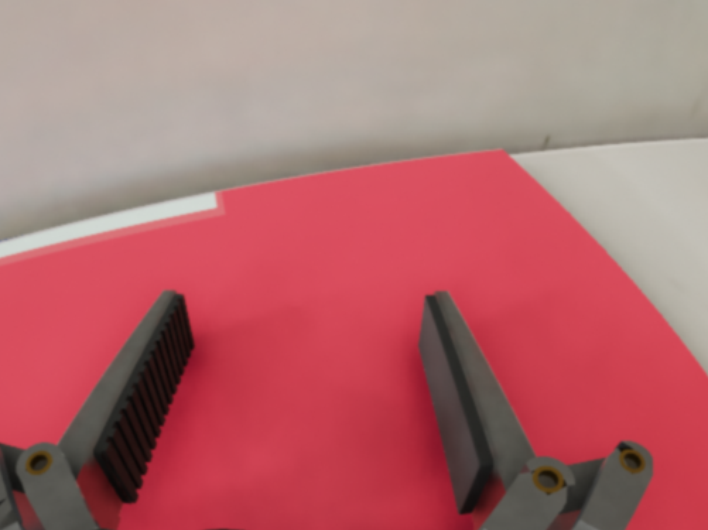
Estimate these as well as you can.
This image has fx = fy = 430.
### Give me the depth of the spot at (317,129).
0.238 meters

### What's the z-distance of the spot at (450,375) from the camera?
0.099 meters

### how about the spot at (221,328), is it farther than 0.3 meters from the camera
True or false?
false

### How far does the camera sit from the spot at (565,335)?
0.144 meters

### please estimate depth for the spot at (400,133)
0.260 meters

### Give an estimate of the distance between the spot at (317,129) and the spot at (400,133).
0.055 meters

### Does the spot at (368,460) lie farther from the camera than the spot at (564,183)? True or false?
false

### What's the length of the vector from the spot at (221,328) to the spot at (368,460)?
0.066 meters

